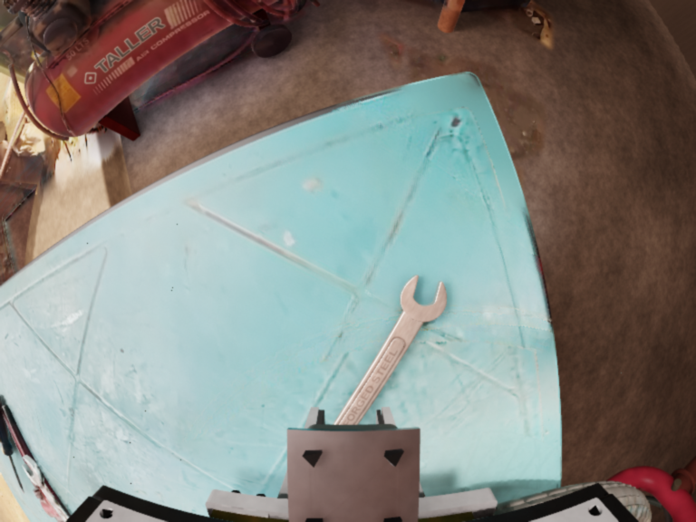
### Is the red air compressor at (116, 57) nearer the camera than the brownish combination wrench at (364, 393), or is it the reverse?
the brownish combination wrench

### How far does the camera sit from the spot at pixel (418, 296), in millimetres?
201 mm

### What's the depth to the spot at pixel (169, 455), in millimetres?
207 mm

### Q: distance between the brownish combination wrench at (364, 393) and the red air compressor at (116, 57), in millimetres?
949 mm

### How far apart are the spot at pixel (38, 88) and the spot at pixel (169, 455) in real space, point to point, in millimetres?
993 mm

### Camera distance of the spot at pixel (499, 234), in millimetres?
199 mm

